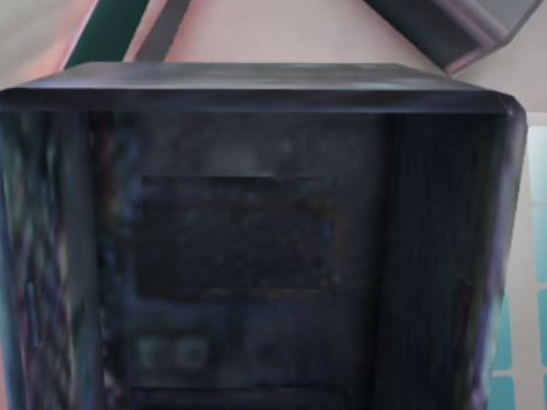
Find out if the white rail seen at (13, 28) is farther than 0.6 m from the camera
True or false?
False.
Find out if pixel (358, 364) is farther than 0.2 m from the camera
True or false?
False.
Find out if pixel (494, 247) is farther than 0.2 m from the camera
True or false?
False.
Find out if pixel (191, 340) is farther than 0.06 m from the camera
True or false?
True.
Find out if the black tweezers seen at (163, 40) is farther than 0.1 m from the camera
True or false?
True.
